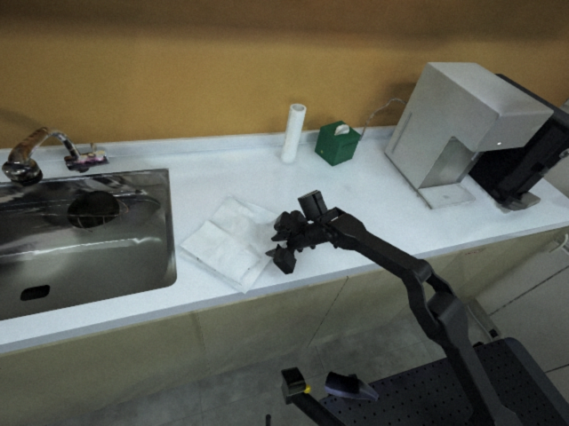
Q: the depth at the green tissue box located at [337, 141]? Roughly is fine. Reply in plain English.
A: It's about 107cm away.
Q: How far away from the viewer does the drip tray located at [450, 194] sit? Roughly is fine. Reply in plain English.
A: It's roughly 109cm from the lens.
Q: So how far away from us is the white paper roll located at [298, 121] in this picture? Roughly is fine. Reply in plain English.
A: Maybe 99cm.
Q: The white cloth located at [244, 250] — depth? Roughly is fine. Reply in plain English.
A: 81cm.
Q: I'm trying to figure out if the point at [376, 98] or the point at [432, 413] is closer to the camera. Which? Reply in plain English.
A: The point at [432, 413] sits closer.
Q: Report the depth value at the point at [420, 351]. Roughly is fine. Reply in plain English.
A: About 158cm.
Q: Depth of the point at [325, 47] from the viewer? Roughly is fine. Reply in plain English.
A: 97cm or so.
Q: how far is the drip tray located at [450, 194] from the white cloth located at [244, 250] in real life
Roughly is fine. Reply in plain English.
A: Looks like 80cm.
